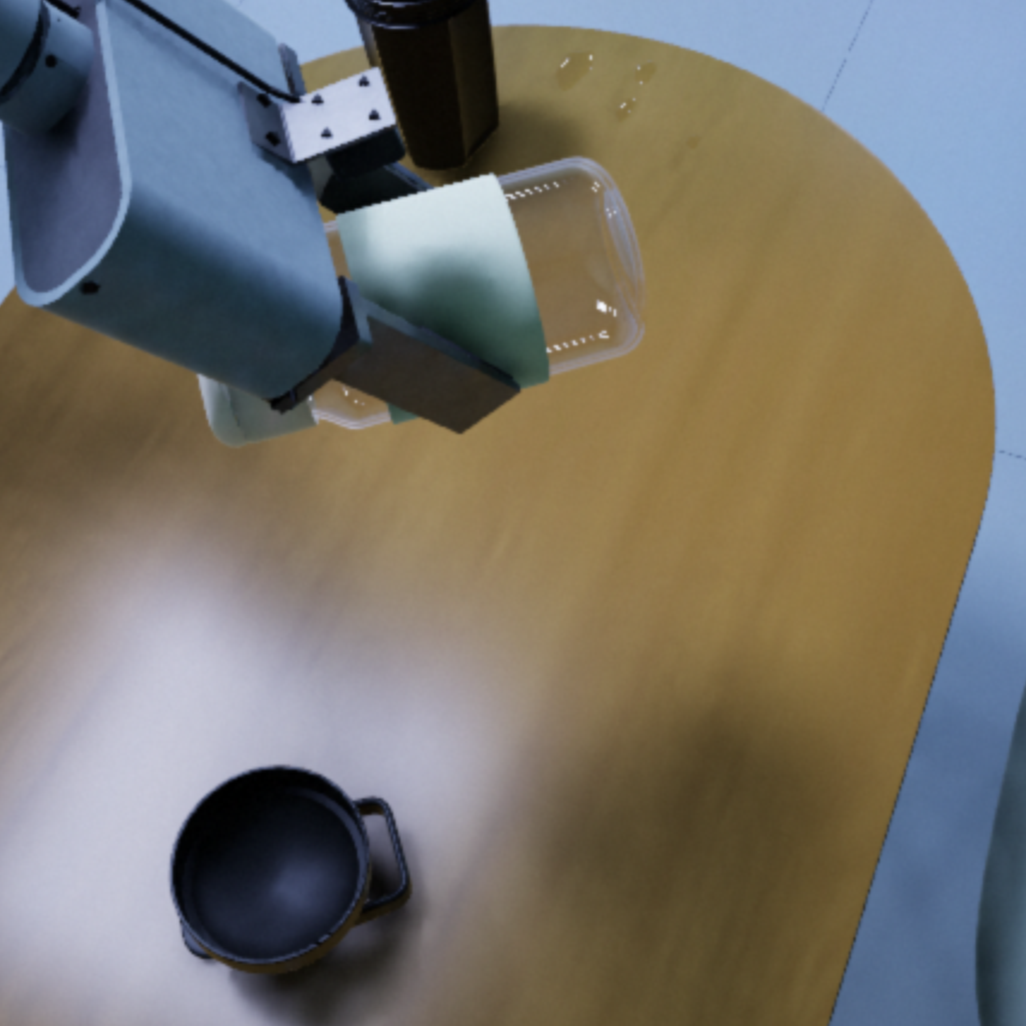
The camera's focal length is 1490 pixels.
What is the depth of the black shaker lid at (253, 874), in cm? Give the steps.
True span ≈ 10.4 cm
Edges: (173, 897), (397, 834)
Span in pixels = √((397 − 173)² + (897 − 834)²) = 233 px
Distance from the camera = focal length × true span / span in pixels = 1490 × 10.4 / 233 = 66.5 cm
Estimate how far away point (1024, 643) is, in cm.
136.6
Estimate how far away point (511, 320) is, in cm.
51.9
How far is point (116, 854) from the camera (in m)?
0.721
